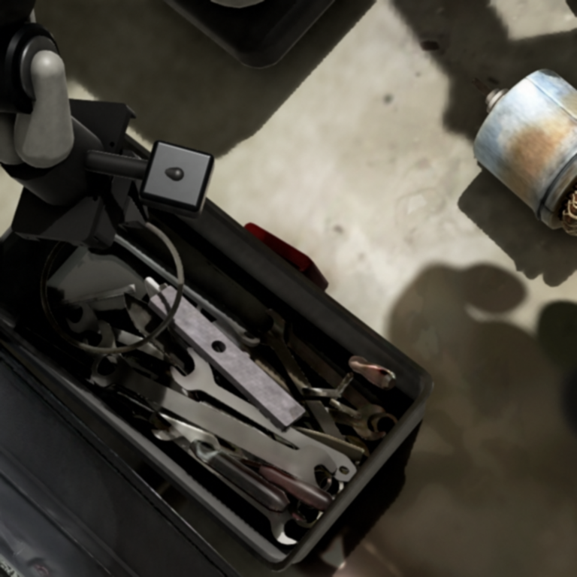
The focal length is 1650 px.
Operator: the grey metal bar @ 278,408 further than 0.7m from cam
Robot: Yes.
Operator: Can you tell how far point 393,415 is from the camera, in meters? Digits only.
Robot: 1.24
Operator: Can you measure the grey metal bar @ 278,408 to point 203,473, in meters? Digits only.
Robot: 0.09
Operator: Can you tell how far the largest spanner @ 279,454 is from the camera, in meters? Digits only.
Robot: 1.22
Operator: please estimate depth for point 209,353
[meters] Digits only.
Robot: 1.24
